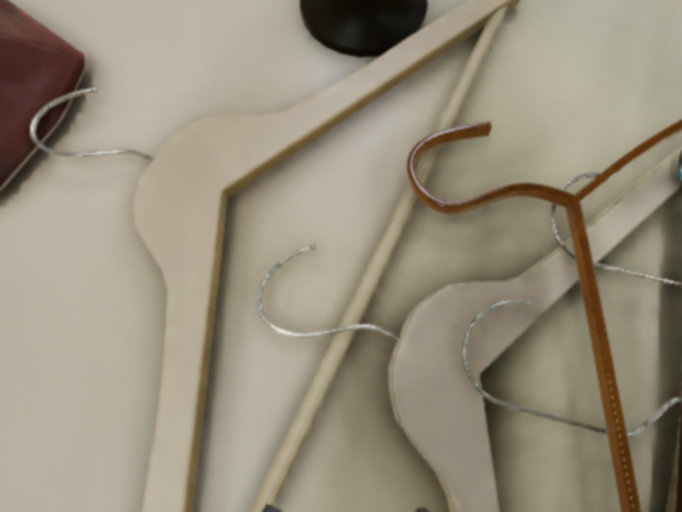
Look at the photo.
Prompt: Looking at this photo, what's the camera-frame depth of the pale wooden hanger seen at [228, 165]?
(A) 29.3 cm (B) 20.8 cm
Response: B

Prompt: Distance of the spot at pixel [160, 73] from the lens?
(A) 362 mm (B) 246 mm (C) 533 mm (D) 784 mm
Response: B

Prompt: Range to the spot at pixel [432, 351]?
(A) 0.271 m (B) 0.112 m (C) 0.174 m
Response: C

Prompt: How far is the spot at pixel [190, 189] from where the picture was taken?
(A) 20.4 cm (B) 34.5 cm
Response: A

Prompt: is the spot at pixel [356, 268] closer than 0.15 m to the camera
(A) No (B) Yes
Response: A

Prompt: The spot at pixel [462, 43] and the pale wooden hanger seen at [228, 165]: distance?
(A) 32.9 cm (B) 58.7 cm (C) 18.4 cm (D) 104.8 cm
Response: C

